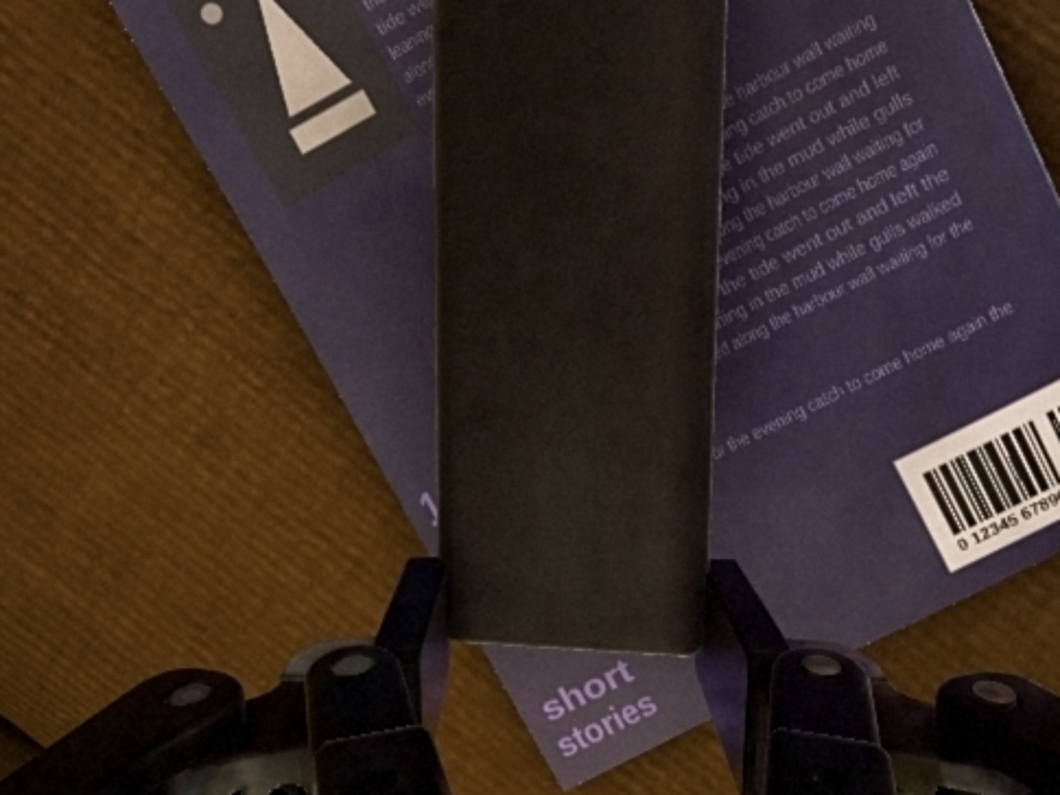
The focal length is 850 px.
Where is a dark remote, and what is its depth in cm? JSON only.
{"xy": [573, 44], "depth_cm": 13.4}
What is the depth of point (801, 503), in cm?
18.6
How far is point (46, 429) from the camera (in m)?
0.216
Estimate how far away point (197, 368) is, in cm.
20.9
